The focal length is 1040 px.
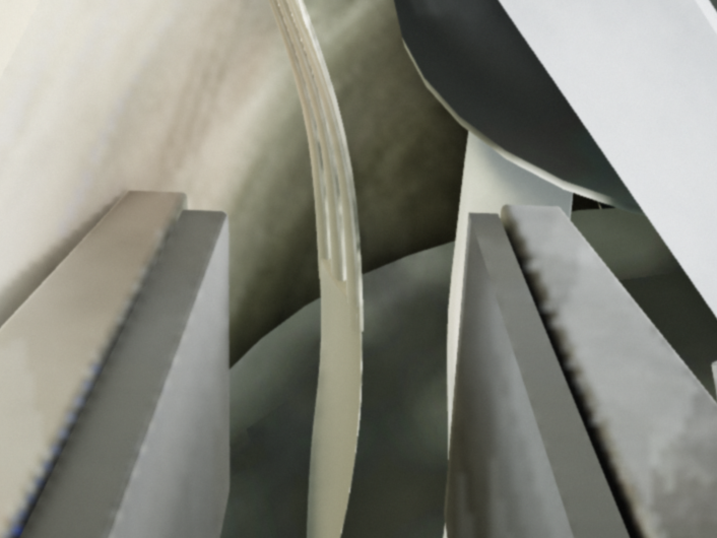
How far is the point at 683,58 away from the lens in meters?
0.085

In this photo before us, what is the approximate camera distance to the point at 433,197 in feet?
0.467

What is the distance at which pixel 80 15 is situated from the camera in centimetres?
5.5

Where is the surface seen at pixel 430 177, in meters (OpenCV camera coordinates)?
(0.010, -0.013, 0.142)

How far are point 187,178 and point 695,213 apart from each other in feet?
0.139

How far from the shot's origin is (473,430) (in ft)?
0.209

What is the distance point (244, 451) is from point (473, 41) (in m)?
0.054

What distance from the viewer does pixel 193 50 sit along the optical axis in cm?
7.2

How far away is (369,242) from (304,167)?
0.018 meters

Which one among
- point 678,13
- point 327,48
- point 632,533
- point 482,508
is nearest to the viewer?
point 632,533

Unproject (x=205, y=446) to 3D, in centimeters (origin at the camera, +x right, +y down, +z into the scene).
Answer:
(-0.9, 1.1, 6.3)

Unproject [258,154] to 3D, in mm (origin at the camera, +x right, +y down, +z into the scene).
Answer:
(-10, -12, 109)

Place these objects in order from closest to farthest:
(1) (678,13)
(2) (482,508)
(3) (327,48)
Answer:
(2) (482,508) < (1) (678,13) < (3) (327,48)

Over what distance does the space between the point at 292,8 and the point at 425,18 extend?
0.154 feet

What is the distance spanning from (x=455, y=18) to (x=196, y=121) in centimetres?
4.3

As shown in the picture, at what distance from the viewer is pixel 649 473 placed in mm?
40

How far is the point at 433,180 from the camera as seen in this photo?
5.59 inches

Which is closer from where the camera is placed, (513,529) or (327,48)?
(513,529)

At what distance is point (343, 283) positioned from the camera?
0.079m

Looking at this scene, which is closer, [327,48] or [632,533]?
[632,533]

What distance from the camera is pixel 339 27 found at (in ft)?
0.359

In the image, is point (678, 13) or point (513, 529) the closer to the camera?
point (513, 529)
